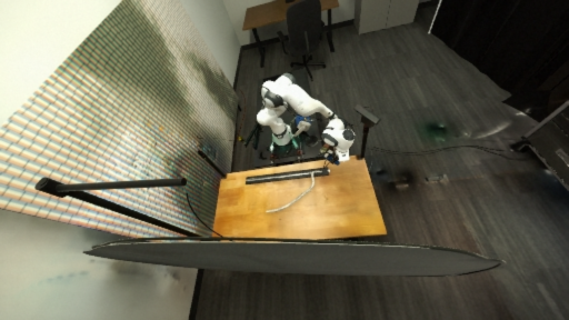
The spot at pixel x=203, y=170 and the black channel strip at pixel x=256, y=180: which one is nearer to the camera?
the black channel strip at pixel x=256, y=180
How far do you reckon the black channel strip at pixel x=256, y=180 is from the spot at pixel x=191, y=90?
3.9 feet
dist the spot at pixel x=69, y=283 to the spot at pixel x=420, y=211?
8.4 feet
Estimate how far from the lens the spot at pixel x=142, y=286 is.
4.6 feet
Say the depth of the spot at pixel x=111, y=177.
3.7 feet
